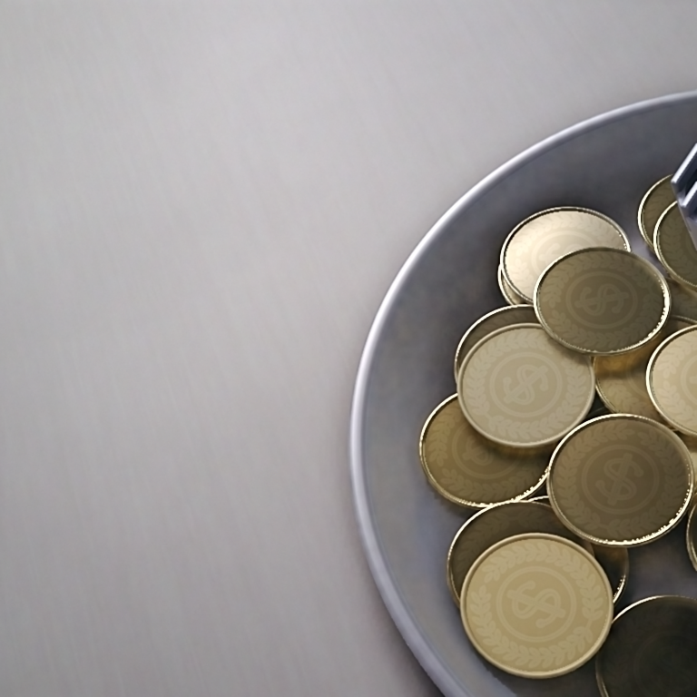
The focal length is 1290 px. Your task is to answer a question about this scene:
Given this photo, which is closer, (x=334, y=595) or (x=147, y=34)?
(x=334, y=595)

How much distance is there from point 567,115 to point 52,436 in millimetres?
172

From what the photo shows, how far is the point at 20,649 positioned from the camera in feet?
1.03

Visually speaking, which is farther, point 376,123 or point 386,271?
point 376,123

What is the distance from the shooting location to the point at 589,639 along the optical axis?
28.3 centimetres

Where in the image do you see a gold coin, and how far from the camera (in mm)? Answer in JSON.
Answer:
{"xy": [648, 495], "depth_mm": 297}

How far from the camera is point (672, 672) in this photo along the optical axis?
0.920ft

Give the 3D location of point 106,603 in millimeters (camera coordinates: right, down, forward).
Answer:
(-59, 63, 316)

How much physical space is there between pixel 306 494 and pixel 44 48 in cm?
19.3

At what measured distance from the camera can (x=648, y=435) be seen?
0.30 m

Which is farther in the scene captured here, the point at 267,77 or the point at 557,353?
the point at 267,77

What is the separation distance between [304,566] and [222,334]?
0.242 feet

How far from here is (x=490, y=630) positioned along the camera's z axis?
0.29m

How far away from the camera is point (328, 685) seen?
0.972 feet

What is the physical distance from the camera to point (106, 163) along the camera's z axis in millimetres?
395

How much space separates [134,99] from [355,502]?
0.17 metres

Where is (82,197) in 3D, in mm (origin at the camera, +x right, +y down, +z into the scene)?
(-80, -45, 389)

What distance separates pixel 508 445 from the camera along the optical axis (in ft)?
1.02
